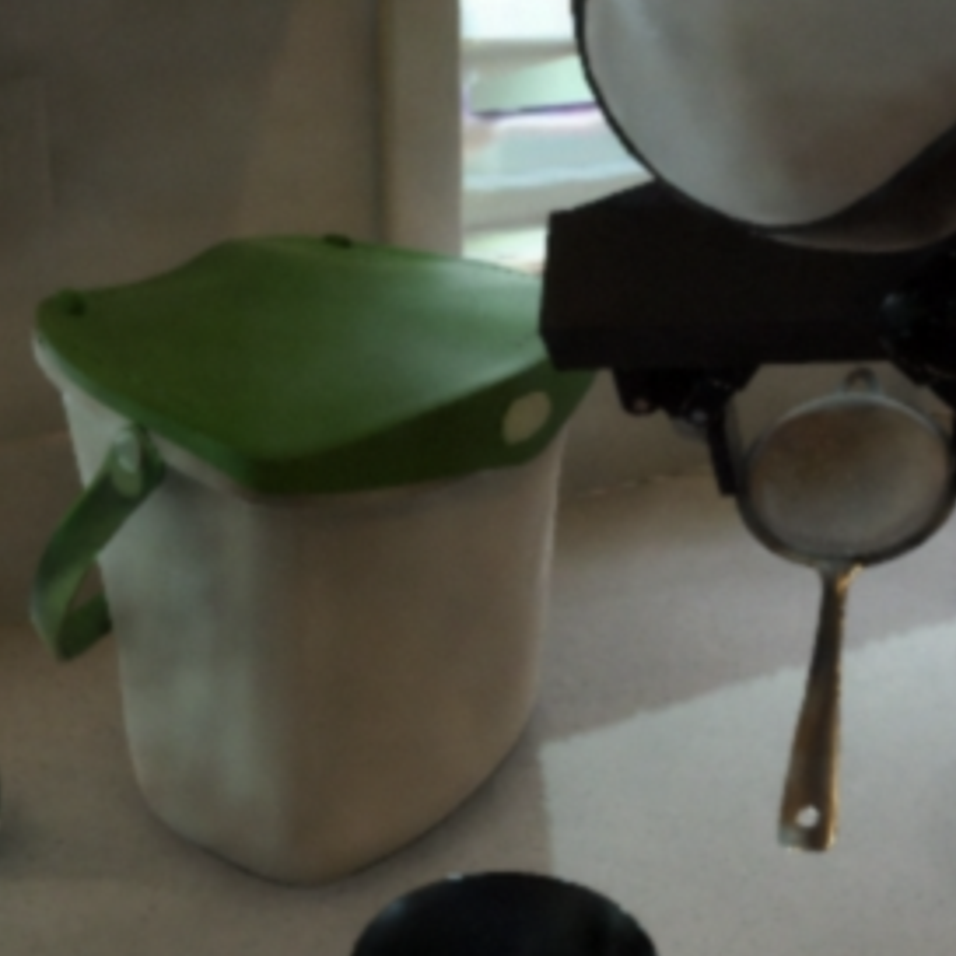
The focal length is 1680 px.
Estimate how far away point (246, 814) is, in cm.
70.8
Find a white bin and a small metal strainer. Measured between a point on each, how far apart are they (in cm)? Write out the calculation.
White bin: at (344, 576), depth ≈ 66.5 cm
Small metal strainer: at (884, 488), depth ≈ 55.3 cm
Offset across the image ≈ 19.5 cm
Depth offset = 66.5 - 55.3 = 11.2 cm
Total distance = sqrt(offset across the image^2 + depth offset^2) = sqrt(19.5^2 + 11.2^2) = 22.5 cm
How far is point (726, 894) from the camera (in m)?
0.715
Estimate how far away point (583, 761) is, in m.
0.818
